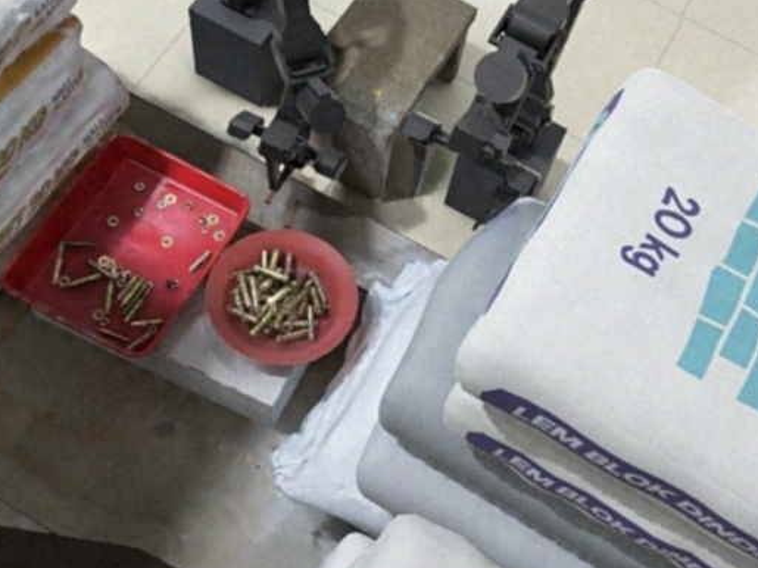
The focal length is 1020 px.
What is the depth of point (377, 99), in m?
1.695
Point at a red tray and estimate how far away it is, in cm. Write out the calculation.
Position in the image: (91, 203)
Opposite edges: (60, 197), (194, 291)
Size in pixels = √((194 − 60)² + (291 − 197)²) = 164 px
Real size ≈ 24.6 cm
Distance from the camera = focal length × real size ÷ size in pixels = 1020 × 24.6 ÷ 164 = 153.0 cm
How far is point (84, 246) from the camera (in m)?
1.513
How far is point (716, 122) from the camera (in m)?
0.947
